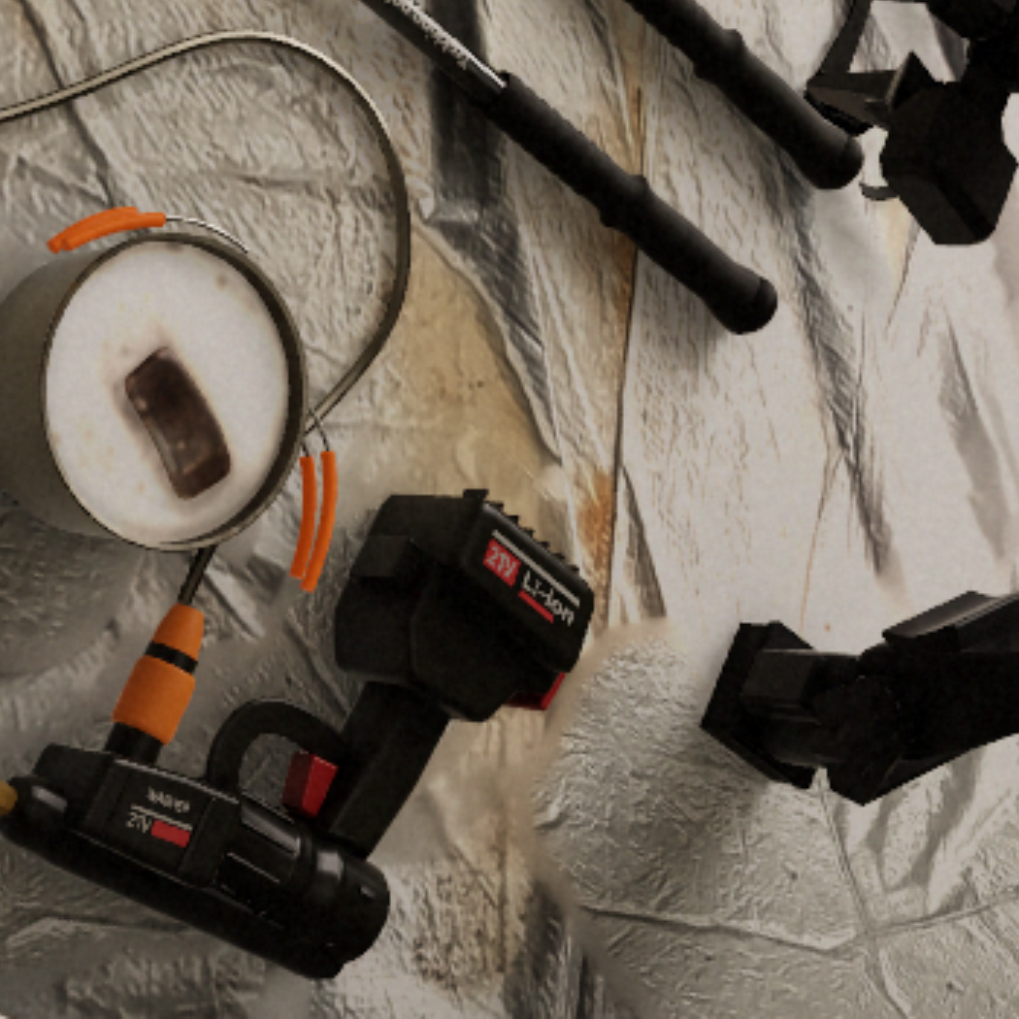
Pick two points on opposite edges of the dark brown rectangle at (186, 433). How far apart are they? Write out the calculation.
Physical span ≈ 5.8 cm
Endpoints: (148, 356), (211, 485)
Span in pixels = √((211 − 148)² + (485 − 356)²) = 144 px
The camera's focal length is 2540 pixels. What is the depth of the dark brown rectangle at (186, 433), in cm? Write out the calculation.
Depth = focal length × physical span ÷ span in pixels = 2540 × 5.8 ÷ 144 = 102.3 cm
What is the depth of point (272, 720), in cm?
106.4
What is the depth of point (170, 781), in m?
1.006
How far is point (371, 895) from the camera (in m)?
1.066
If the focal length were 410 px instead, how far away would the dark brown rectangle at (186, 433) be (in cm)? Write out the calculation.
Depth = focal length × physical span ÷ span in pixels = 410 × 5.8 ÷ 144 = 16.5 cm
